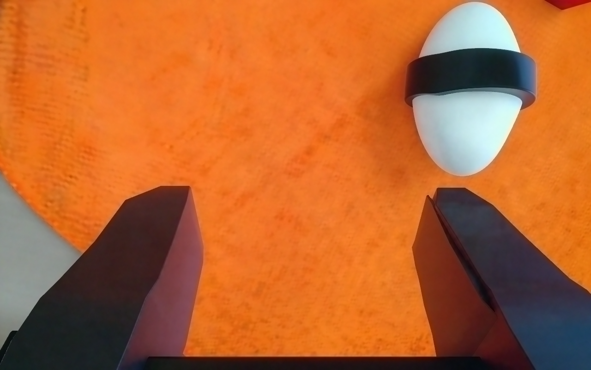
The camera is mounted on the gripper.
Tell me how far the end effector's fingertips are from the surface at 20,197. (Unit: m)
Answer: 0.104
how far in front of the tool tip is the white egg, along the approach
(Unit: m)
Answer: 0.037
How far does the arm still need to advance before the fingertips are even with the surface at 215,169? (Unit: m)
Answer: 0.043
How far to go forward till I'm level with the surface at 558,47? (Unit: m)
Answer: 0.091
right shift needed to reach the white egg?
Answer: yes
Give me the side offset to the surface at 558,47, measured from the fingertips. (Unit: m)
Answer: 0.104 right
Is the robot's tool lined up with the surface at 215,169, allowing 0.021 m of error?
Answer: no
